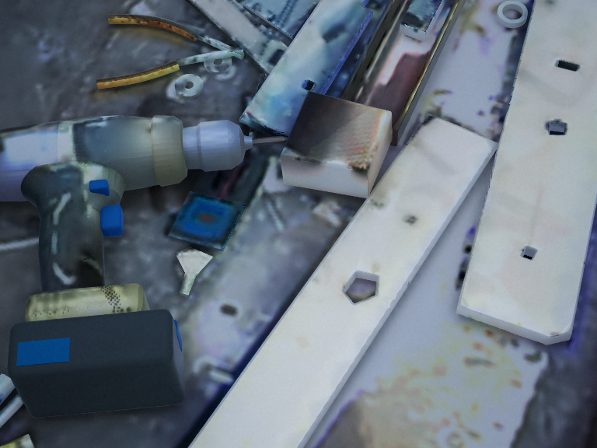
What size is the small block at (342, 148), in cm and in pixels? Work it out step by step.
Real span ≈ 7.8 cm
Opposite edges: (289, 135), (383, 159)
Span in the image = √((383 - 289)² + (159 - 135)²) = 97 px
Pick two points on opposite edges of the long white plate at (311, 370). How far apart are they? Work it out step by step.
Real span ≈ 6.5 cm
Opposite edges: (313, 273), (383, 323)
Span in the image = √((383 - 313)² + (323 - 273)²) = 86 px
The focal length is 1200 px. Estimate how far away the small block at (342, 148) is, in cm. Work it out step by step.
Depth = focal length × real span / span in the image = 1200 × 7.8 / 97 = 96.5 cm
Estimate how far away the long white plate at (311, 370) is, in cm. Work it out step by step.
Depth = focal length × real span / span in the image = 1200 × 6.5 / 86 = 90.7 cm
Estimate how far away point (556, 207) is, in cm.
91.8
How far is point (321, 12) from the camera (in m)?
1.027
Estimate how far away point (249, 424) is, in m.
0.835
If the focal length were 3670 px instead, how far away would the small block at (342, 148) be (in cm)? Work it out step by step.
Depth = focal length × real span / span in the image = 3670 × 7.8 / 97 = 295.1 cm
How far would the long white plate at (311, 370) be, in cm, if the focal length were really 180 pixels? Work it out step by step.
Depth = focal length × real span / span in the image = 180 × 6.5 / 86 = 13.6 cm
